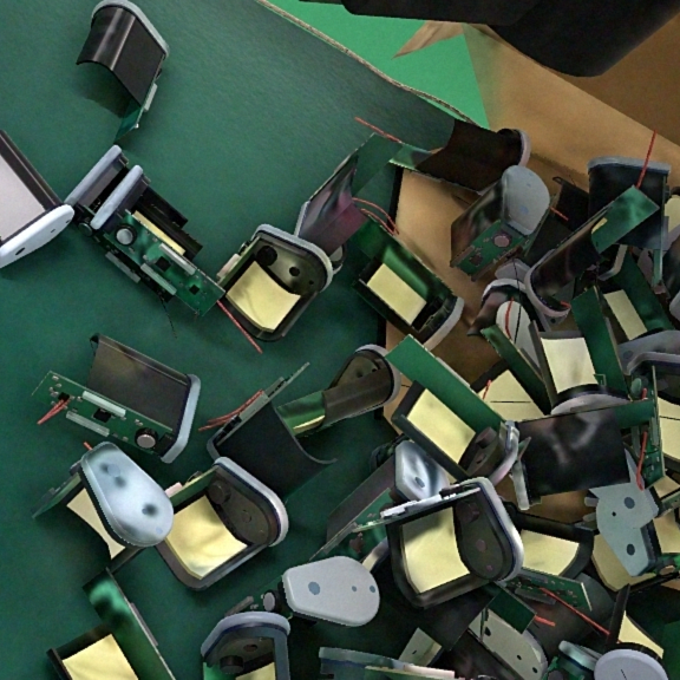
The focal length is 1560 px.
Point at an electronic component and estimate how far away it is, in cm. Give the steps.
Position in the image: (198, 549)
Endpoints: (159, 555), (267, 487)
Size in the image = √((267 - 159)² + (555 - 487)²) = 128 px
Actual size ≈ 4.5 cm
Distance from the camera = focal length × actual size / size in the image = 1560 × 4.5 / 128 = 54.8 cm
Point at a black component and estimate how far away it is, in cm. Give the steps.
Position in the image: (126, 376)
Endpoints: (104, 435), (130, 348)
Size in the image = √((130 - 104)² + (435 - 348)²) = 91 px
Actual size ≈ 3.2 cm
Distance from the camera = focal length × actual size / size in the image = 1560 × 3.2 / 91 = 54.9 cm
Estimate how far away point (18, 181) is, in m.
0.562
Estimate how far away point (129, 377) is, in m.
0.537
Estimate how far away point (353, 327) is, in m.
0.635
